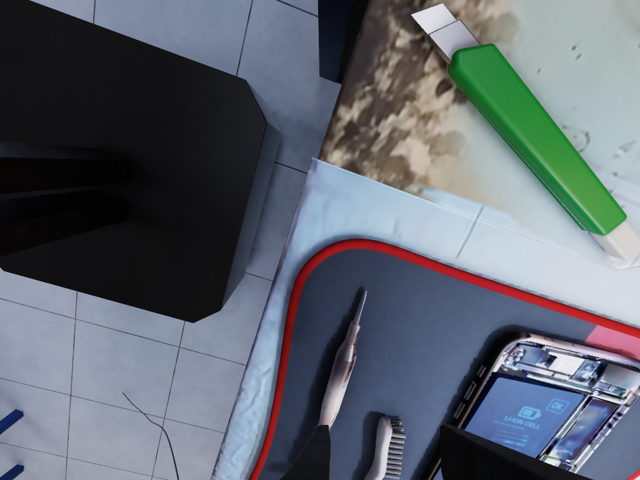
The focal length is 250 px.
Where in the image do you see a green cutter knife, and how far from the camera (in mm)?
[557, 160], 91 mm

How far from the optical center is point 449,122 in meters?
0.095

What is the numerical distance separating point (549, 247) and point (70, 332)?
1.422m

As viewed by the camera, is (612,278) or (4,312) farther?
(4,312)

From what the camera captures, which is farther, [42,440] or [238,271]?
[42,440]

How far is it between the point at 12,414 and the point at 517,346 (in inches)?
72.54

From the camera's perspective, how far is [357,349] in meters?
0.121

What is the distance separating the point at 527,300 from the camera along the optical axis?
0.113 meters

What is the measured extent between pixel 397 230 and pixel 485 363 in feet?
0.259

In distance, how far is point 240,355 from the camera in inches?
39.31

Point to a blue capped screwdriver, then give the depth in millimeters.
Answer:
(337, 390), 117 millimeters

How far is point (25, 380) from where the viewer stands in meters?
1.041

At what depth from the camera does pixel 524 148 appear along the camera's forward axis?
91 mm

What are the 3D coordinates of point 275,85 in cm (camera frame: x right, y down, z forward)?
(-12.8, -44.7, 72.2)

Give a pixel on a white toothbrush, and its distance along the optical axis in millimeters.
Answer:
[384, 455], 127 millimeters

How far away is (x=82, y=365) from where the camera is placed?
1.018m

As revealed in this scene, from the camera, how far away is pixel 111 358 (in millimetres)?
1006

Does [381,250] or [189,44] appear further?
[189,44]

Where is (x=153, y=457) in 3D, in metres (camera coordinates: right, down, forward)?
(-0.785, 1.023, 1.170)

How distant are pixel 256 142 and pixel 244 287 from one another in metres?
0.554
